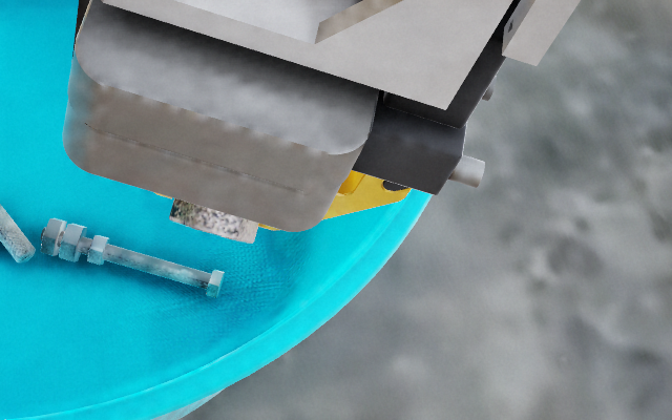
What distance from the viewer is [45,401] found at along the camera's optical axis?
0.471m

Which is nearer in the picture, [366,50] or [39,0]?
[366,50]

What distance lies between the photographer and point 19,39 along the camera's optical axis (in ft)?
1.781

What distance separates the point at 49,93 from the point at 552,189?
0.206 metres

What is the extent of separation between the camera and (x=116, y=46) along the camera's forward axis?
17.9 centimetres

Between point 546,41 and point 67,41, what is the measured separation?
15.77 inches

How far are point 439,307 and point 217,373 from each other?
0.595 ft

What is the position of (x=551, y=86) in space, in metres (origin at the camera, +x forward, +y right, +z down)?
(0.564, 0.091, -0.052)

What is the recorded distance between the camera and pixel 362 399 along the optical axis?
490mm

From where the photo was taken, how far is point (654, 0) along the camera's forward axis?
0.594 metres

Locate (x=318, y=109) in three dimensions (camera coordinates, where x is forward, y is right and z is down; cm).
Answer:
(18.3, -0.2, -1.4)

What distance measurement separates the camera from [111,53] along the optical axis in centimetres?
17.9

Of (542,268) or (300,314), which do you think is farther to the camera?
(542,268)

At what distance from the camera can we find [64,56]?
54.1cm

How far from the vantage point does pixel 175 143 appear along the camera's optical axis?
18.3 centimetres

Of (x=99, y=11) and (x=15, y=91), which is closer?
(x=99, y=11)

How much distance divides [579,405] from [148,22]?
13.70 inches

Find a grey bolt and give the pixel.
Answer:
(99,251)
